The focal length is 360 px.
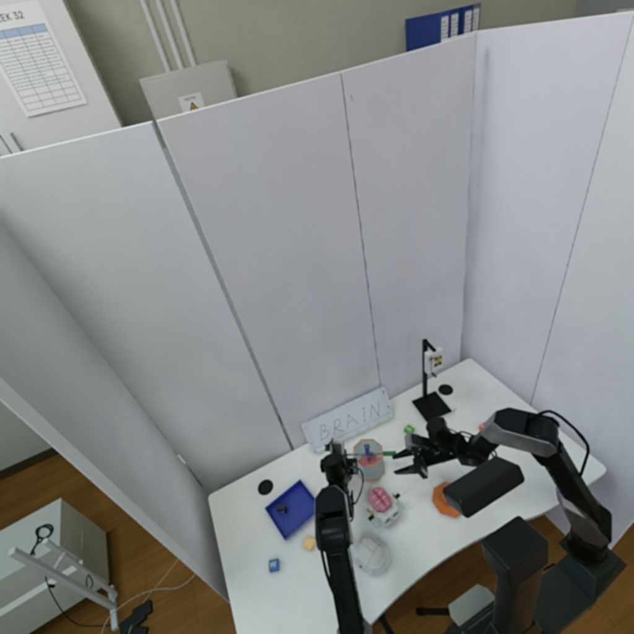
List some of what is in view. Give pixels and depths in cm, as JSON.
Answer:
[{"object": "skull", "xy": [387, 516], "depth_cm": 109.1}, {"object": "blue square container", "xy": [305, 505], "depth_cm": 122.2}, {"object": "brain", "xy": [377, 498], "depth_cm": 110.6}, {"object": "black stand", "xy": [427, 406], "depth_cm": 142.9}, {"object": "skullcap", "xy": [377, 554], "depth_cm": 103.2}, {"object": "white board", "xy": [347, 415], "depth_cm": 138.5}]

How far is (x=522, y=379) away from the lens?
1374 millimetres

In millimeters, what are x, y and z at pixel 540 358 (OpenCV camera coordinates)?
(770, 144, 1249)

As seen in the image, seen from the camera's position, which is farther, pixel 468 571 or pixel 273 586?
pixel 468 571

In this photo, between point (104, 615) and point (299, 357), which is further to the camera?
point (104, 615)

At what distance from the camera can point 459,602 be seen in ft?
3.110

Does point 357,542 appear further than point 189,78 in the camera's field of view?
No

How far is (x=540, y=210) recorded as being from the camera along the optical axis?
40.37 inches

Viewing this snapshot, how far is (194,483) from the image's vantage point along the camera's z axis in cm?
139.1

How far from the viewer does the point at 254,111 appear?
2.547 feet

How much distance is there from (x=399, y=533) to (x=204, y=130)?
1.210 m

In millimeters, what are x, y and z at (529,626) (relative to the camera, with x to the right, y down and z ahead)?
(436, 635, 746)

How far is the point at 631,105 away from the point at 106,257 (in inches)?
46.83

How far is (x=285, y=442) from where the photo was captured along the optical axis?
1369 millimetres

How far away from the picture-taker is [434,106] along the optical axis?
967mm

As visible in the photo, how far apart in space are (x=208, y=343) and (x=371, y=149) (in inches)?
27.24

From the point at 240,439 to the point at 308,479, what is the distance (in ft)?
0.923

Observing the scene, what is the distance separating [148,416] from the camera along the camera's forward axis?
3.904 feet
